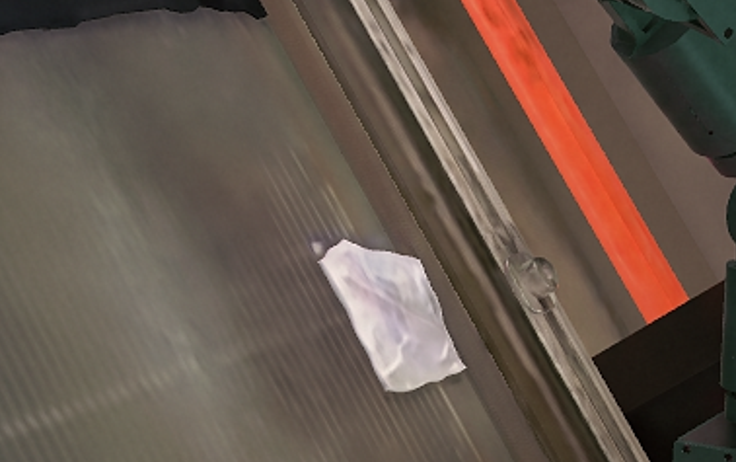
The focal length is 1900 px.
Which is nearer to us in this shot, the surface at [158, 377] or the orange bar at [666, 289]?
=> the surface at [158, 377]
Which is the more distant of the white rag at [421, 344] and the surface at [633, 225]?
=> the surface at [633, 225]
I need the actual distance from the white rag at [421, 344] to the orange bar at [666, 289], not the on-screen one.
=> 0.9m
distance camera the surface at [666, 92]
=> 1.1m
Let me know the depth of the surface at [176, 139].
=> 1.3m
